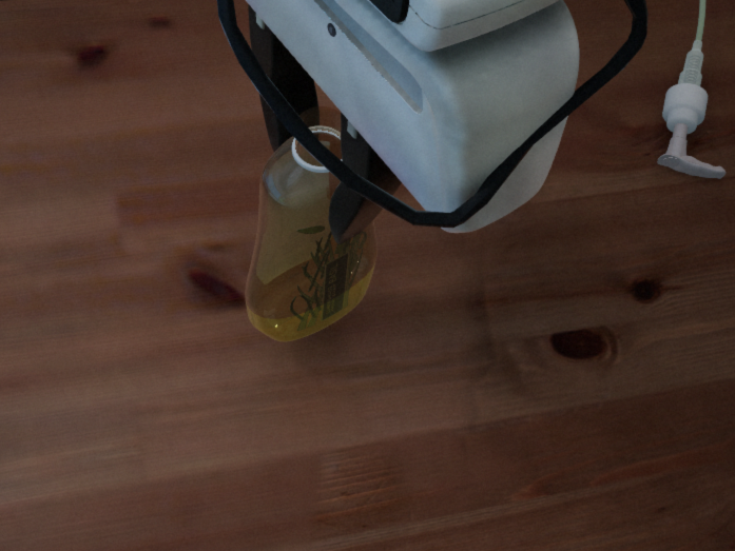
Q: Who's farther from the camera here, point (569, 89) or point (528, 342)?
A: Point (528, 342)
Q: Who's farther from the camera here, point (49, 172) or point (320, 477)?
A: Point (49, 172)
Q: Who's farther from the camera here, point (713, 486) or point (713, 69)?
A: Point (713, 69)
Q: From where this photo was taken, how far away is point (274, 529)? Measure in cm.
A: Approximately 48.0 cm
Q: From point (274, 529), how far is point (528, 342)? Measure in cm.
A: Approximately 18.2 cm
